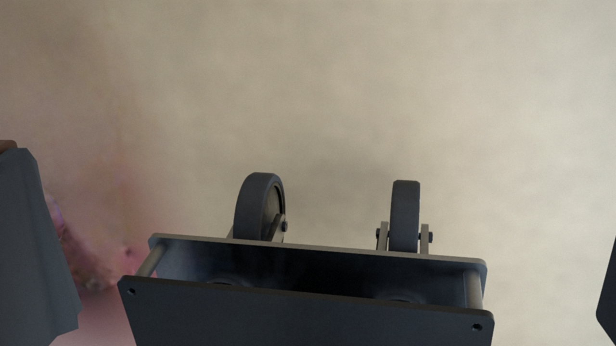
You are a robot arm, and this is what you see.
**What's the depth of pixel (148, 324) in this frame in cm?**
71.2 centimetres

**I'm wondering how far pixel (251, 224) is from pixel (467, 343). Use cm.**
38.2 centimetres

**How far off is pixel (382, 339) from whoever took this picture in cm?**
64.0 centimetres

